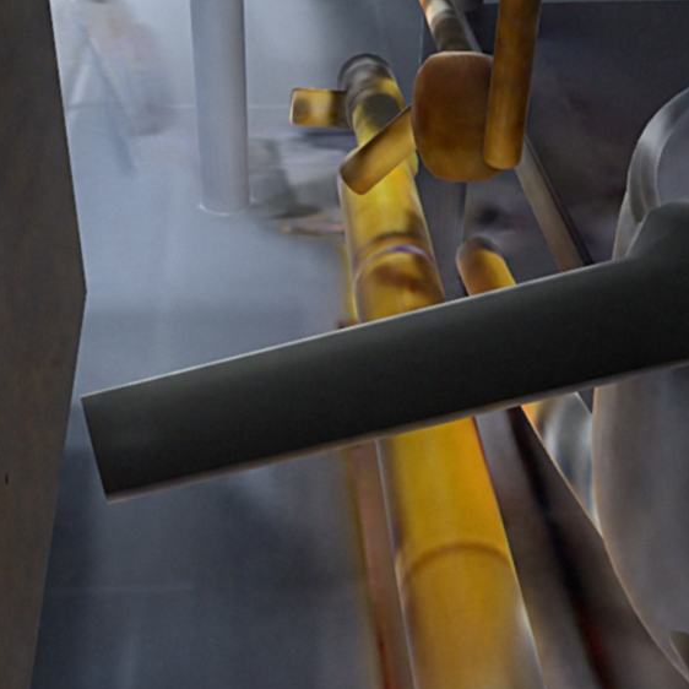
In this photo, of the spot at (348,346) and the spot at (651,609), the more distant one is the spot at (651,609).
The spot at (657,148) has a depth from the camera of 0.347 meters.
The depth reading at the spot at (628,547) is 0.338 meters.
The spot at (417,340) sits 0.268 meters from the camera.
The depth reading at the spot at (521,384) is 0.264 meters.
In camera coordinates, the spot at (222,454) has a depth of 0.253 meters.
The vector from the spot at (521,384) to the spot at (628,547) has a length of 0.097 meters.
